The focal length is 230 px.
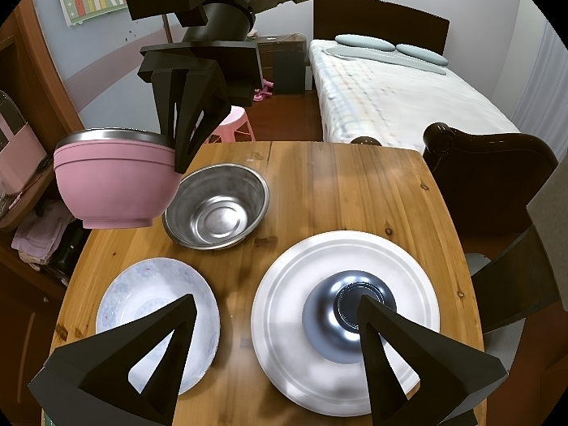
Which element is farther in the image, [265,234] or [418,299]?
[265,234]

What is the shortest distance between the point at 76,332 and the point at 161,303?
7.08 inches

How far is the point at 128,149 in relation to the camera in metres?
0.12

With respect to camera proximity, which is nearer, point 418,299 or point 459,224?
point 418,299

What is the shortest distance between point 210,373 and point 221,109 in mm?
278

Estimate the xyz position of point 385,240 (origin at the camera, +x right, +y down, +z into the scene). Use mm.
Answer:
(139, 37, 293)

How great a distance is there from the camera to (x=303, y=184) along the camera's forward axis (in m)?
0.39

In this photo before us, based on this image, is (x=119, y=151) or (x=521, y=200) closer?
(x=119, y=151)

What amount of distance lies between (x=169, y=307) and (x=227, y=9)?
22.4 cm

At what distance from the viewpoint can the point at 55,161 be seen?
108mm

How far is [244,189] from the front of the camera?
359 millimetres

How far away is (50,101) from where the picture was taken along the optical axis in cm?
34.4

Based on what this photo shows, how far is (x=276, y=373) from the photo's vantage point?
0.653 ft

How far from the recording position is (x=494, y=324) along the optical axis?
0.25 meters

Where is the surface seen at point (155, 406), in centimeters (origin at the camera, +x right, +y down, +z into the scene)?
(-5.5, 8.3, 6.4)

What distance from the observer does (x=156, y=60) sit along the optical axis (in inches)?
5.34

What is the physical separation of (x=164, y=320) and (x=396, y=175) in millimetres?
431
